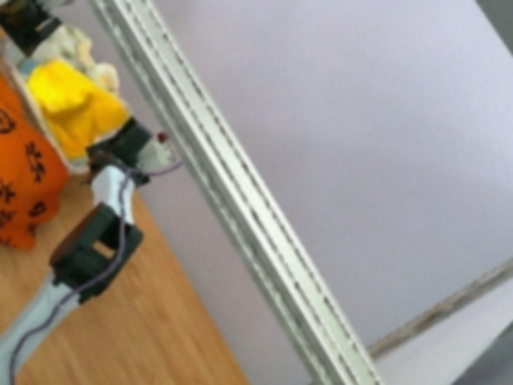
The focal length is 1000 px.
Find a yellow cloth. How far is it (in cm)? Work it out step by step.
Pixel: (94, 107)
Endpoints: (54, 60), (97, 135)
Size in the image = √((97 − 54)² + (135 − 60)²) = 86 px
Physical size ≈ 18.9 cm
Distance = focal length × physical size ÷ size in the image = 1000 × 18.9 ÷ 86 = 219.8 cm
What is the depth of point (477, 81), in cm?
196.7
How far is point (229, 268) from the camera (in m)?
2.270
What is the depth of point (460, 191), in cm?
199.7
